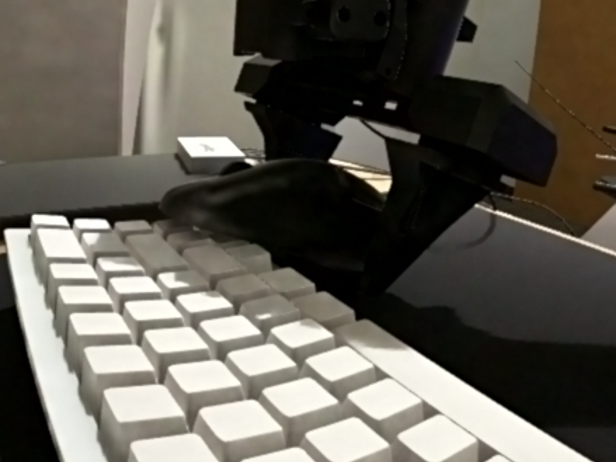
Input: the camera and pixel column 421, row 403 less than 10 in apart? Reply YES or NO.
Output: YES
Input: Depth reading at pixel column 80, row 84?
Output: About 22.3 in
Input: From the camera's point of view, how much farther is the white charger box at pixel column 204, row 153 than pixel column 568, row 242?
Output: About 2.7 in
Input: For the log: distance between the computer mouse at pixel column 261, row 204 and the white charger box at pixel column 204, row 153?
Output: About 8.5 in
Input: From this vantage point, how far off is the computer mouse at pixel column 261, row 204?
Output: About 9.4 in
